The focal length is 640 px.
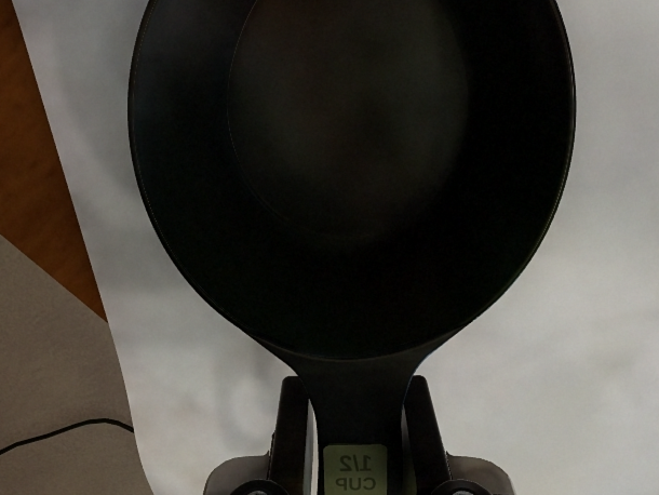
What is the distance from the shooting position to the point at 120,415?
3.869 feet

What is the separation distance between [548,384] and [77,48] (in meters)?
0.176

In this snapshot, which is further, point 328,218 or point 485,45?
point 328,218

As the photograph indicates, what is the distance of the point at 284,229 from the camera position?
15.8 centimetres

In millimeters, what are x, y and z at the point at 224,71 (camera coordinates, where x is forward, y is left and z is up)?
(145, 24, 40)

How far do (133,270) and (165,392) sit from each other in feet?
0.144

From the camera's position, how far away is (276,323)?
13.5 centimetres

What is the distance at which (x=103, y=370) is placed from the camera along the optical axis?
1.145m

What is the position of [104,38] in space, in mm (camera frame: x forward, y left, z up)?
(175, 61, 57)

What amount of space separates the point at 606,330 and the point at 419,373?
61 millimetres

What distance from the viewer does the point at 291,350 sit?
0.430ft

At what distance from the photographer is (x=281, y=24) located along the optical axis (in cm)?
14.2

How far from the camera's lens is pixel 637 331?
20.3cm

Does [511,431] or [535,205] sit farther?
[511,431]

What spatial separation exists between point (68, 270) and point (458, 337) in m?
0.126

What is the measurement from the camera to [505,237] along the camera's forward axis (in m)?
0.131

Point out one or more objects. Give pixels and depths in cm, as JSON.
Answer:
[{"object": "black measuring cup", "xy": [400, 196], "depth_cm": 15.7}]

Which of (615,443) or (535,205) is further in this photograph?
(615,443)
